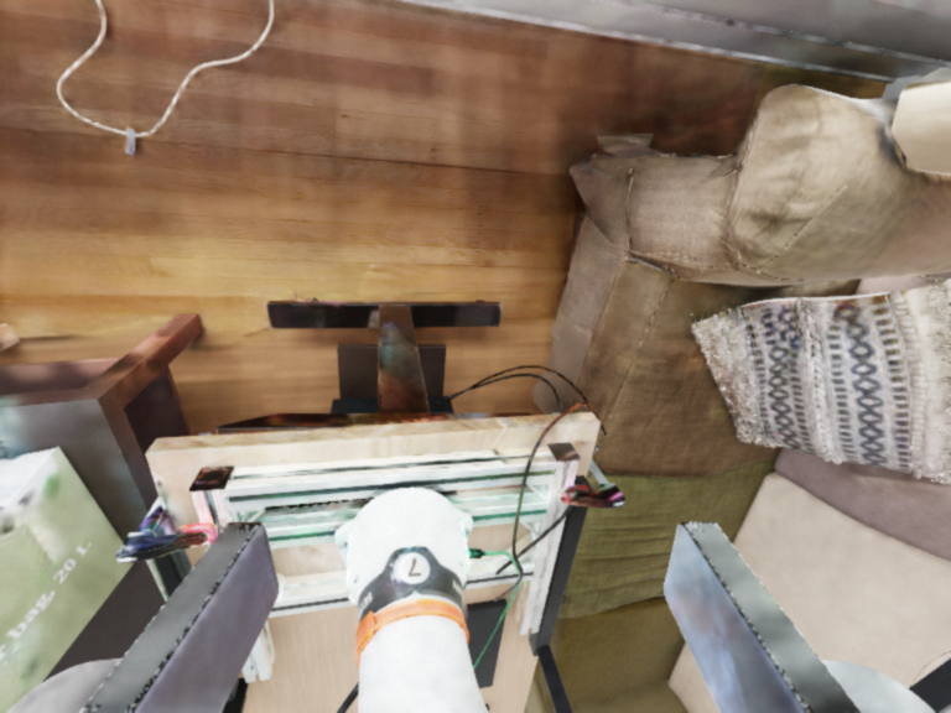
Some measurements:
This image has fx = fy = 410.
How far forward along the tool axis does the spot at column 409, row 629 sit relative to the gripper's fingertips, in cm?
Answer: 19.3 cm
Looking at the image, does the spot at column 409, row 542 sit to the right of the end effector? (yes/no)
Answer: no
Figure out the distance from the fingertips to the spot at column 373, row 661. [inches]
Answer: 15.1 in
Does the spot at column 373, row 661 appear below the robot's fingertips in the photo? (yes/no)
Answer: yes
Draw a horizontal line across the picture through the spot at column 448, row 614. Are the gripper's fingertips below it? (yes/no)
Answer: no
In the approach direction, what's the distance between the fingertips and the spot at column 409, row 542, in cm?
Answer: 28.6 cm
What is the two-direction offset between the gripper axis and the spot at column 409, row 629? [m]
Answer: left 0.063 m; down 0.314 m
